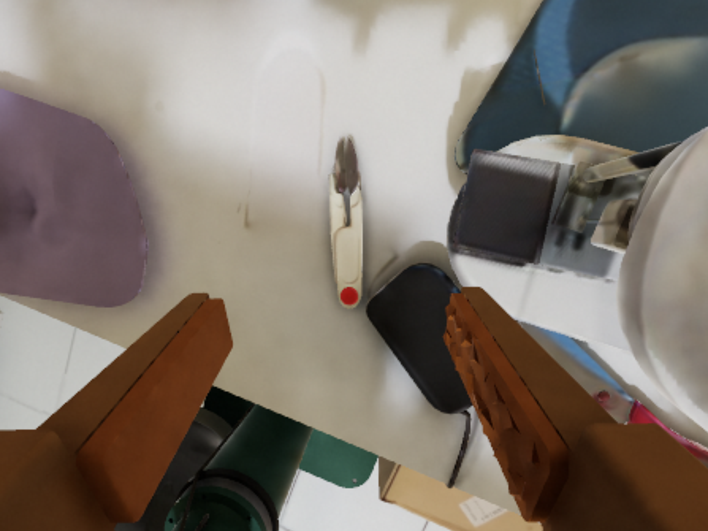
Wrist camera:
Of the spot at pixel (67, 208) and the spot at pixel (653, 43), which is a longer way from the camera?

The spot at pixel (67, 208).

I'd like the distance from the camera to the white thread snips @ (344, 263). Roughly is fine.

21 cm.

Between the spot at pixel (159, 403) and the white thread snips @ (344, 263), what's the distance? Roughly is fine.

18 cm.

